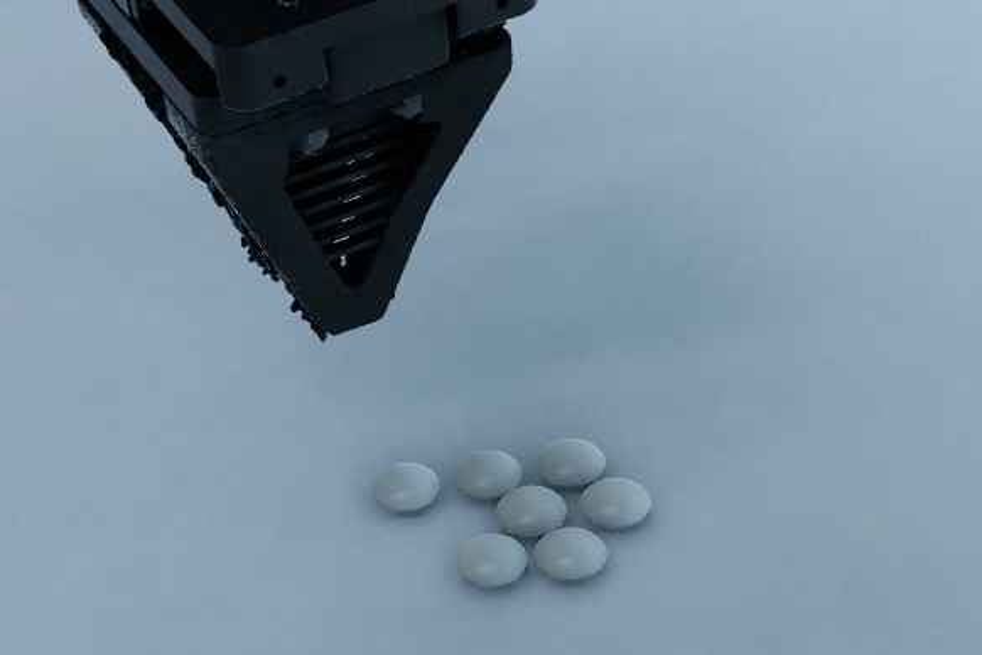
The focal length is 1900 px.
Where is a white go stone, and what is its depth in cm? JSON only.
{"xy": [400, 481], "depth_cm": 46.6}
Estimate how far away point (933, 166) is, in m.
0.560
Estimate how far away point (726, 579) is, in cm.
44.2
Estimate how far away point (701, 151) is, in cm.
57.4
